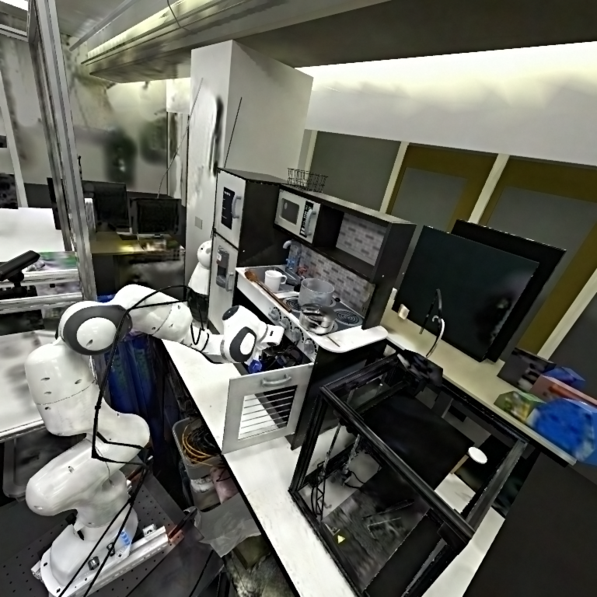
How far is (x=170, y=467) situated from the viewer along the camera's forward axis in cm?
183.4

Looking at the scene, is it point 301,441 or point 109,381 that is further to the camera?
point 109,381

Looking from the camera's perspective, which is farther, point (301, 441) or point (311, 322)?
point (301, 441)

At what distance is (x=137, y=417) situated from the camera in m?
0.77

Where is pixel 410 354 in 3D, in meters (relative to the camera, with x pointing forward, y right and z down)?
(0.883, 0.339, 0.169)

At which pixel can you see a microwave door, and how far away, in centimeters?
(288, 212), 121.9 centimeters

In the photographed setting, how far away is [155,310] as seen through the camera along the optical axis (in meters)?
0.71

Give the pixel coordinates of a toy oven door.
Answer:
(267, 411)

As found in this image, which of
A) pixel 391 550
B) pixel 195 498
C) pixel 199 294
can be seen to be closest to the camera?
pixel 391 550

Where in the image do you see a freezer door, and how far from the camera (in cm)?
(228, 186), 127.3 cm

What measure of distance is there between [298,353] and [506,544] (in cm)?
196.8

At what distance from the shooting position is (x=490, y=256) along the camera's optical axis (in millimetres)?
999

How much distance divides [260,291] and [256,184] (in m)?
0.43

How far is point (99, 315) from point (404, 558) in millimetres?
1078

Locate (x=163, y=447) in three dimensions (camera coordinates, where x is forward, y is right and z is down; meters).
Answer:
(1.882, -0.874, 0.964)

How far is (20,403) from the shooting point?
48.02 inches

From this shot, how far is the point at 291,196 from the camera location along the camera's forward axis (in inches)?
46.51

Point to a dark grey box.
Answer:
(522, 373)

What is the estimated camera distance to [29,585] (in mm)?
755

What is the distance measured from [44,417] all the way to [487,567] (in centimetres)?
236.0

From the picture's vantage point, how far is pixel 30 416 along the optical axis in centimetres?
118.1
